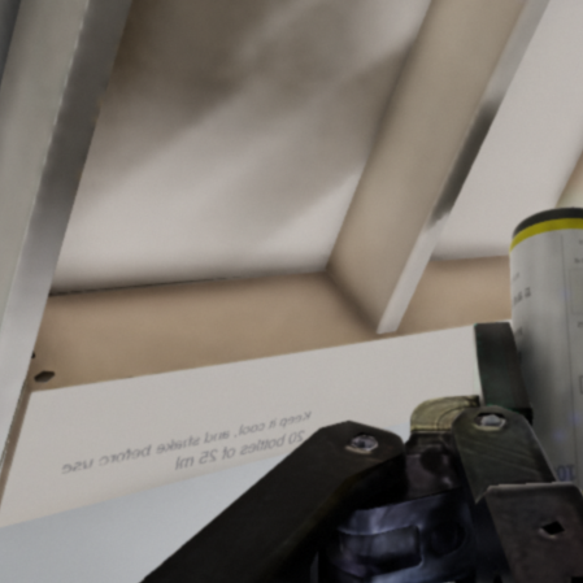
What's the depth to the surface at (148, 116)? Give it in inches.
6.5 in
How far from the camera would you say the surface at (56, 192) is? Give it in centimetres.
13.6 cm
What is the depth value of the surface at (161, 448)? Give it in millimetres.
187 mm
